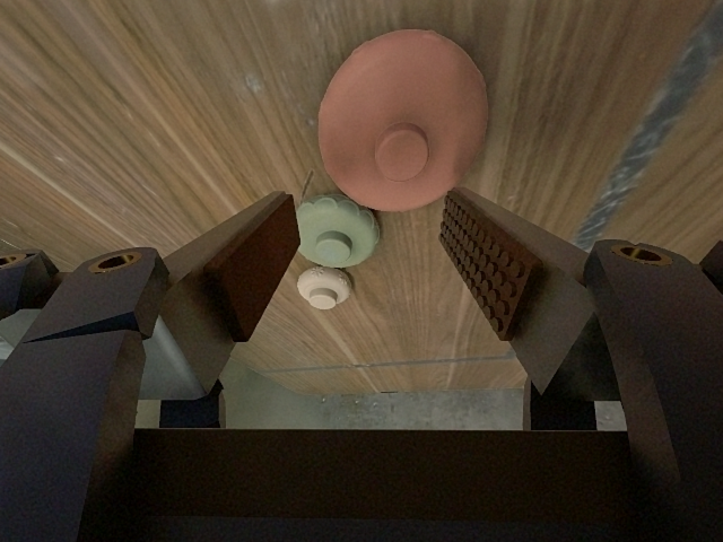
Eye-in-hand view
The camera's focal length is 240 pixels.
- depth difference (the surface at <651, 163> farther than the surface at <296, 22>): 4.4 cm
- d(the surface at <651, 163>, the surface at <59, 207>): 39.7 cm
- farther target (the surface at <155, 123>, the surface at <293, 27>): The surface at <155, 123>
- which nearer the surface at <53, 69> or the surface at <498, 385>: The surface at <53, 69>
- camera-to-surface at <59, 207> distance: 17.9 cm
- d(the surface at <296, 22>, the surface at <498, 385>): 67.6 cm
